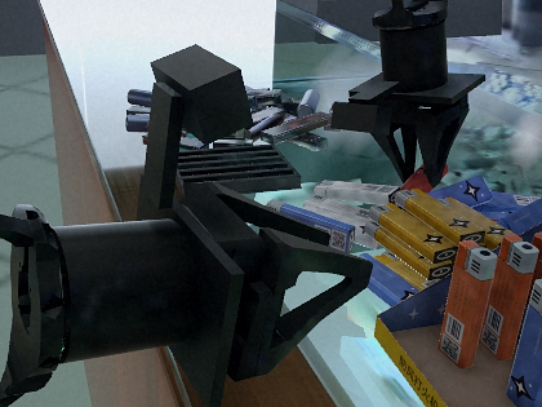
> What's the extra depth of the yellow lighter seen at (435, 251) beyond the surface at (70, 326), in millimetres?
246
> distance the yellow lighter seen at (435, 251) and the orange lighter seen at (469, 299)
Answer in millimetres.
91
> What's the 3D distance the surface at (421, 309) to the surface at (230, 89), in millimetres?
268
> The surface at (447, 129) and the orange lighter seen at (469, 299): which of them is farther from the lens?
surface at (447, 129)
> Which would the camera see as farther away: the surface at (431, 123) or the surface at (230, 89)?
surface at (431, 123)
> Depth to the surface at (421, 309), please. Answer in millimetres.
463
> What distance separates the surface at (112, 384) from the camera, in millimetres?
1001
> The surface at (514, 216) — depth, in millimetres?
565
